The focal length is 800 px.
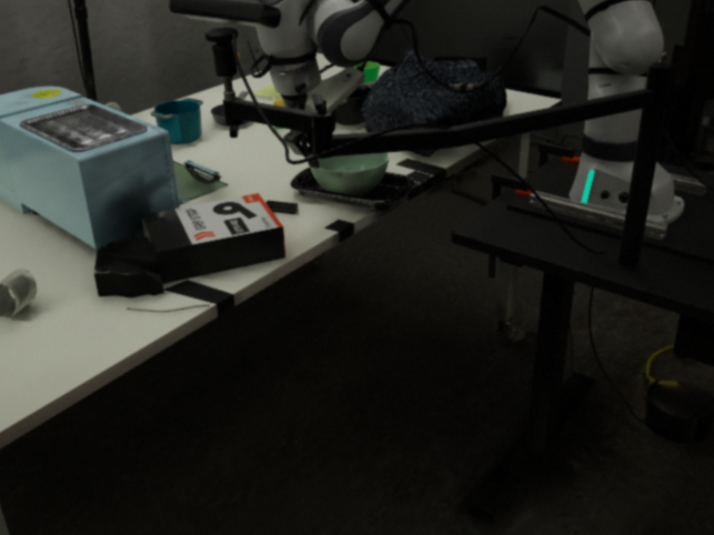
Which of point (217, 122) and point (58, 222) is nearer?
point (58, 222)

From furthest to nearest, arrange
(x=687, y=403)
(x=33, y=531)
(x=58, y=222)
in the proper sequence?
(x=687, y=403), (x=33, y=531), (x=58, y=222)

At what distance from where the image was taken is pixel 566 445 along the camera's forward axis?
6.909 ft

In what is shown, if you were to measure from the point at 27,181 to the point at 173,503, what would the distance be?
872 mm

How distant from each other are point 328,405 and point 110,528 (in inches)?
26.11

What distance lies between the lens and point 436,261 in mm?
2969

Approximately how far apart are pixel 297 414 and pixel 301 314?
0.508m

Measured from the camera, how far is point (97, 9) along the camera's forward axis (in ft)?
7.880

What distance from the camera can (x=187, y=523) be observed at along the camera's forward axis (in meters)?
1.903

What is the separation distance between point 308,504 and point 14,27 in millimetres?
1534

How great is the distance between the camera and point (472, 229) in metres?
1.569

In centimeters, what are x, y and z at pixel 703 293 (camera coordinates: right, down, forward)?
(58.1, 4.4, 134.0)

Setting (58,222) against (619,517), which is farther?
(619,517)

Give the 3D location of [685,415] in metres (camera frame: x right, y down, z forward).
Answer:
(0.848, 0.382, 2.067)

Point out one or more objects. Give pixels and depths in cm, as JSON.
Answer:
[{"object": "grey hollow cylinder", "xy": [27, 286], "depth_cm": 128.9}, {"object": "light blue toy oven", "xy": [136, 170], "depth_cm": 143.9}, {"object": "teal pot", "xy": [185, 109], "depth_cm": 201.2}]

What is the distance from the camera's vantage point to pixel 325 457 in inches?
82.05

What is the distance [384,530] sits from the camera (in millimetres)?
1874

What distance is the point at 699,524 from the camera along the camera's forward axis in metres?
1.871
